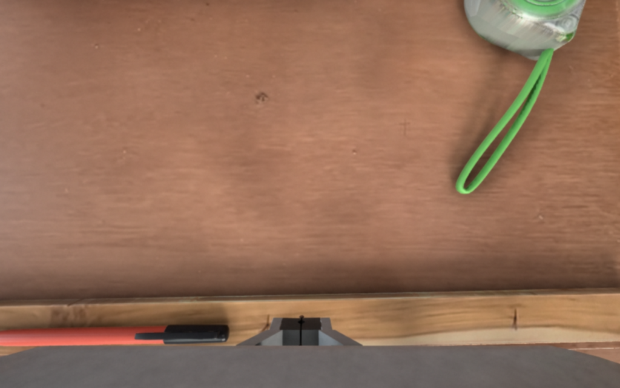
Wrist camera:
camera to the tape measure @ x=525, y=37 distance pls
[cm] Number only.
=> 17
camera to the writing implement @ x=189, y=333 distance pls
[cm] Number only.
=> 15
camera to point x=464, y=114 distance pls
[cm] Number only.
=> 19
